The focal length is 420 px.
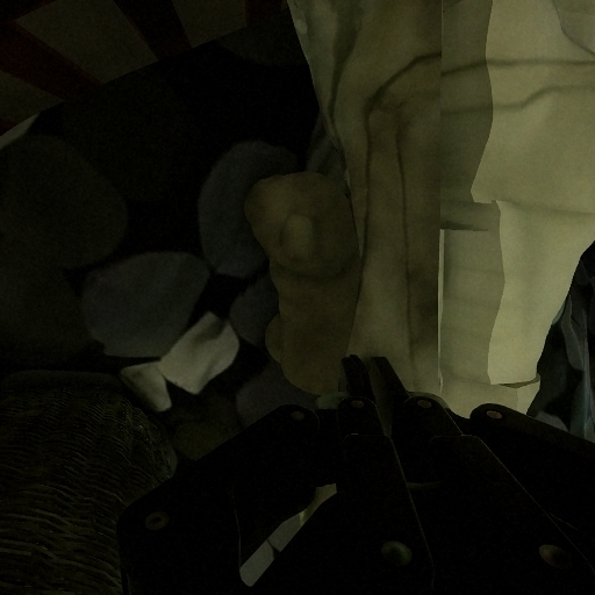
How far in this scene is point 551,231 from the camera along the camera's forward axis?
17.6cm

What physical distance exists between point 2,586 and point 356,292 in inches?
9.21

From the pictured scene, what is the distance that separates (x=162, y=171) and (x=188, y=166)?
0.058 ft

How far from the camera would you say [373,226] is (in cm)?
19.2

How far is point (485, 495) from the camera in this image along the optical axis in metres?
0.08

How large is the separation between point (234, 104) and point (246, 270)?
0.13 m

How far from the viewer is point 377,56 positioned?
185 millimetres

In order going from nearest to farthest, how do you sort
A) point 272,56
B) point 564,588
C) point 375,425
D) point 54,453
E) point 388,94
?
1. point 564,588
2. point 375,425
3. point 388,94
4. point 54,453
5. point 272,56

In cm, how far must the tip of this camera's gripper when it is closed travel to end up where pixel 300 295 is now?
12.4

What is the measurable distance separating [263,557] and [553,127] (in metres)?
0.48

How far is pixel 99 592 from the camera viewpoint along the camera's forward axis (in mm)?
186

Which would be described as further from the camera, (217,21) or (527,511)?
(217,21)

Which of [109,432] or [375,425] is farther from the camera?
[109,432]

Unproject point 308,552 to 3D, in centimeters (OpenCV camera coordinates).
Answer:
(0.2, 4.7, 7.6)

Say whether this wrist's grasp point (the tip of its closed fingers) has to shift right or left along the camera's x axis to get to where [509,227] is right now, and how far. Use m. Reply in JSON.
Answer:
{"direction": "right", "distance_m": 0.062}

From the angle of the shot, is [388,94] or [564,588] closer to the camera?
[564,588]

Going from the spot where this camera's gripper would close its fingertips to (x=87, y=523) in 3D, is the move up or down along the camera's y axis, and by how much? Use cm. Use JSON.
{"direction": "down", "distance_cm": 8.4}

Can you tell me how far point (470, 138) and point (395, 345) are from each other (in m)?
0.09

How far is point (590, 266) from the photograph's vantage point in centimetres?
111.5

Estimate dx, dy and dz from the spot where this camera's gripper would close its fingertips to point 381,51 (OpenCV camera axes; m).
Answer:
(0.011, -0.141, 0.013)

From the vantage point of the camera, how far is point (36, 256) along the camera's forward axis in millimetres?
286

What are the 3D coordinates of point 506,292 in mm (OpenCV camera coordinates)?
(87, -2, 174)

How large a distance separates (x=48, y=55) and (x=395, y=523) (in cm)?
38.3

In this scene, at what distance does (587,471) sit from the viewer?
0.10m

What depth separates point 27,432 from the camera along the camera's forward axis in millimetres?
267

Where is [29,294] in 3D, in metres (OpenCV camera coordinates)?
(-0.182, -0.002, 0.283)

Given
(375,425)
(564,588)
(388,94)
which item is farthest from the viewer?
(388,94)
